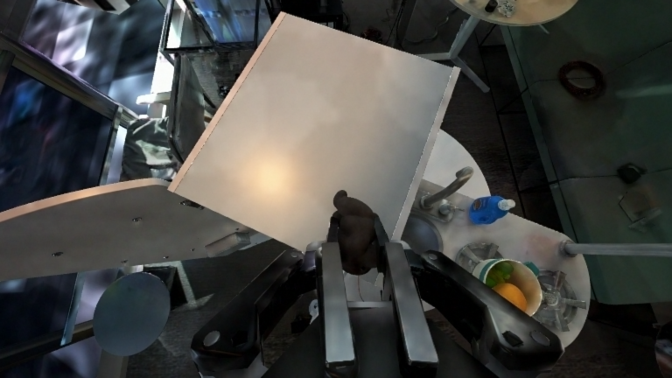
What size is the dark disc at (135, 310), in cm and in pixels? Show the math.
Actual span ≈ 45.5 cm
Opposite edges: (130, 274), (141, 351)
Span in the image = √((141 - 130)² + (351 - 274)²) = 78 px
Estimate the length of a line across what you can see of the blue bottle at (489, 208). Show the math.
Actual span ≈ 6.9 cm
Opposite edges: (489, 196), (489, 223)
Span in the image = 223 - 196 = 27 px
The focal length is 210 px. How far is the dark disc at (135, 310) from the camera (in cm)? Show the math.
Depth = focal length × actual span / span in the image = 210 × 45.5 / 78 = 122.5 cm
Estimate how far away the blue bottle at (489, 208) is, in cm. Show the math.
Depth = focal length × actual span / span in the image = 210 × 6.9 / 27 = 53.7 cm
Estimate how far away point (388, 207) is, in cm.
23.1
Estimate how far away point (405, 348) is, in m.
0.07
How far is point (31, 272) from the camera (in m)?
0.28
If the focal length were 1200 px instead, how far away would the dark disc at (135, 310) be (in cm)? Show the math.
Depth = focal length × actual span / span in the image = 1200 × 45.5 / 78 = 700.0 cm
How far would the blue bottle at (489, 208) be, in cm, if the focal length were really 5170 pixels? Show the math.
Depth = focal length × actual span / span in the image = 5170 × 6.9 / 27 = 1321.2 cm
